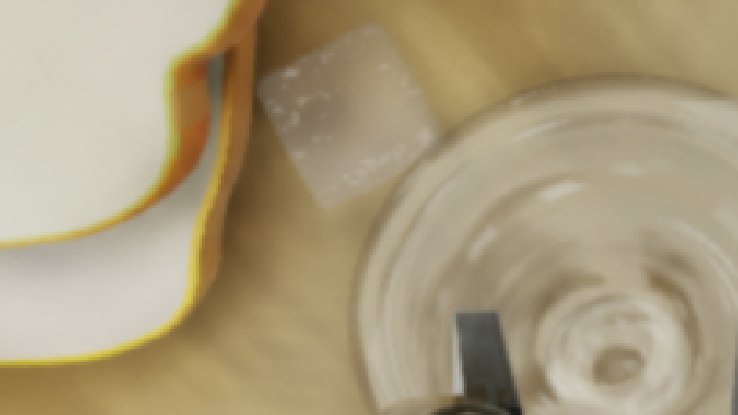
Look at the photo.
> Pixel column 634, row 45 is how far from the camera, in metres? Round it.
Approximately 0.19 m.
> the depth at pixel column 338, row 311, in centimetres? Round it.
Roughly 20 cm from the viewpoint.
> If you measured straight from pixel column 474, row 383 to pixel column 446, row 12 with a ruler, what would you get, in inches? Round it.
They're about 3 in apart.
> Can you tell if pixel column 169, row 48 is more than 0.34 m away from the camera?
no
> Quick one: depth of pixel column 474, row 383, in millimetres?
137 mm.
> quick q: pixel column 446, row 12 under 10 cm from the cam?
no
